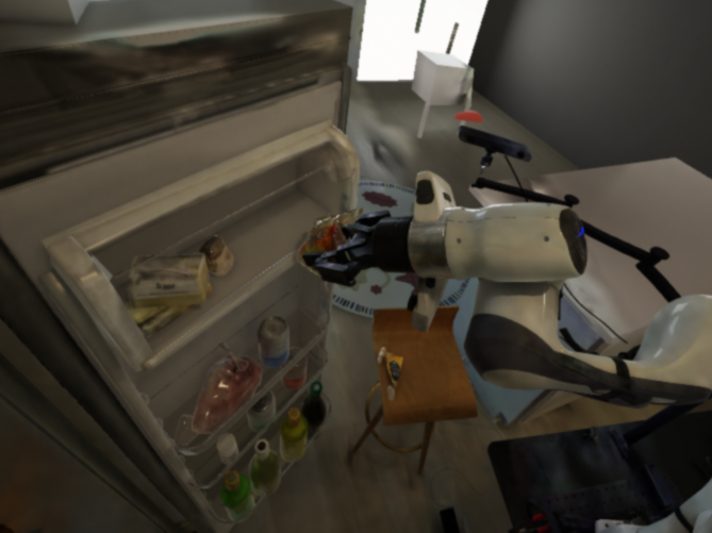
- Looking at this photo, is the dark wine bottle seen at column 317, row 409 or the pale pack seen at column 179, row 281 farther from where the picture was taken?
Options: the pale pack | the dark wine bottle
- the dark wine bottle
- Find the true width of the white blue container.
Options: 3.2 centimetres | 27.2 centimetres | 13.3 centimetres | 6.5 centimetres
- 6.5 centimetres
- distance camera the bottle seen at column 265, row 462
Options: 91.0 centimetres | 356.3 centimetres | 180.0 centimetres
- 91.0 centimetres
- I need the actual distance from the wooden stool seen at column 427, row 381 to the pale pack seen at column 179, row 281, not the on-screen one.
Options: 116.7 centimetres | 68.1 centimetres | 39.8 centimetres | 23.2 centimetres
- 116.7 centimetres
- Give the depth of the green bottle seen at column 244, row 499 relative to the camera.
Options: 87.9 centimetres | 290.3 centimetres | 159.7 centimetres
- 87.9 centimetres
